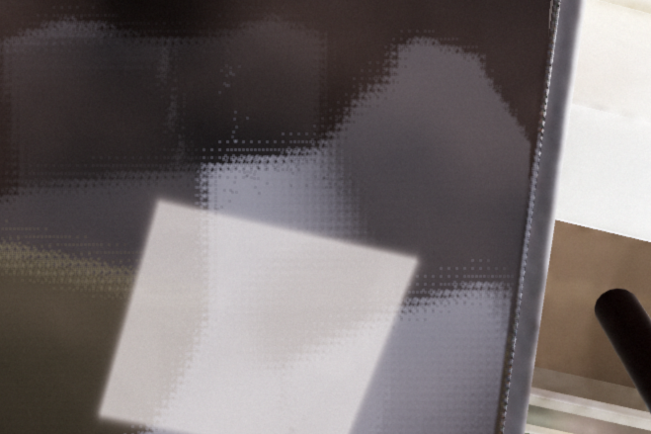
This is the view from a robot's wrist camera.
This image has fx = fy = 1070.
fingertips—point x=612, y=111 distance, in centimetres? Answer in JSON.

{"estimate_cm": 8.8}

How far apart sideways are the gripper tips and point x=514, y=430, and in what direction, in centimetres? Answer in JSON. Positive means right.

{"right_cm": 3.7}

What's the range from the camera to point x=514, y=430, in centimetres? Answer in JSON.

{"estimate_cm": 11.0}

